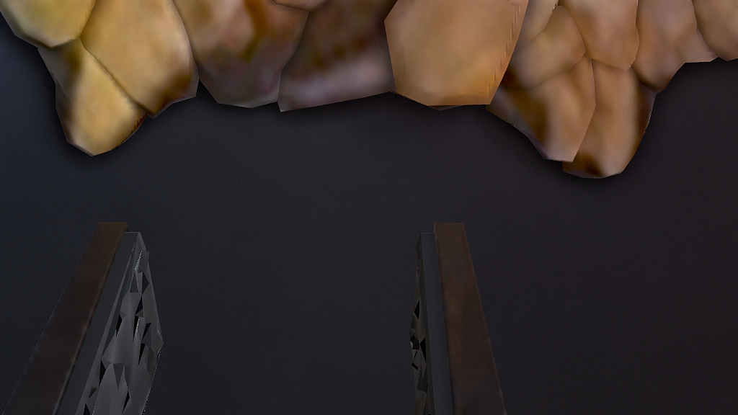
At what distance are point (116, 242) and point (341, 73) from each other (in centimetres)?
16.8

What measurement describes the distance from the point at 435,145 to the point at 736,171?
0.316 ft

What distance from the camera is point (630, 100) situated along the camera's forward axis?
271 mm

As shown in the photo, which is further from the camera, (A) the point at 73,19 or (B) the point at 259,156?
(B) the point at 259,156

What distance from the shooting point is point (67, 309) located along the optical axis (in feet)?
0.340

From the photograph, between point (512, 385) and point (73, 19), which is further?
point (512, 385)

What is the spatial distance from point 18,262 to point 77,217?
2.2 centimetres

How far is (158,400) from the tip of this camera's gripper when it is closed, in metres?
0.156

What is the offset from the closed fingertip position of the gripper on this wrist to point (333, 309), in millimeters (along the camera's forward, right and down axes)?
(155, 1, 22)

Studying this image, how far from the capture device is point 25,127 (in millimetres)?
260

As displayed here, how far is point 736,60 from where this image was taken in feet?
0.885

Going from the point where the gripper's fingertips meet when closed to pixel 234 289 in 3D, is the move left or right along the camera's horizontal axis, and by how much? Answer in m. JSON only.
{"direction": "left", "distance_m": 0.031}

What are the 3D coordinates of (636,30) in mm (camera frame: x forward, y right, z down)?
(268, 85, -56)

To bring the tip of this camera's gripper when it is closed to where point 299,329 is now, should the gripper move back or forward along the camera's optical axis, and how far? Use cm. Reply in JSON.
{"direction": "forward", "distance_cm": 15.2}

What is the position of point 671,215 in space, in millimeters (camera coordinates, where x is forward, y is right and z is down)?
(274, 98, 2)

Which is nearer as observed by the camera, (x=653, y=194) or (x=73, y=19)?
(x=73, y=19)

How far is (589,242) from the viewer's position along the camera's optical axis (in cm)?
27.9

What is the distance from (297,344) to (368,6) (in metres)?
0.111

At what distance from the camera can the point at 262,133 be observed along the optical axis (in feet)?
0.927

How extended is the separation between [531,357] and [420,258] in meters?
0.173

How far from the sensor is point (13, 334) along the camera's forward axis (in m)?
0.253

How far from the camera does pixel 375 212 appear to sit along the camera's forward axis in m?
0.285

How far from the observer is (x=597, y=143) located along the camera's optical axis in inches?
10.73

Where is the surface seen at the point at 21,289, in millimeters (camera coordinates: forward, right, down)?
(256, -105, 25)

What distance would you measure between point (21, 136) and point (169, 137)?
44 mm
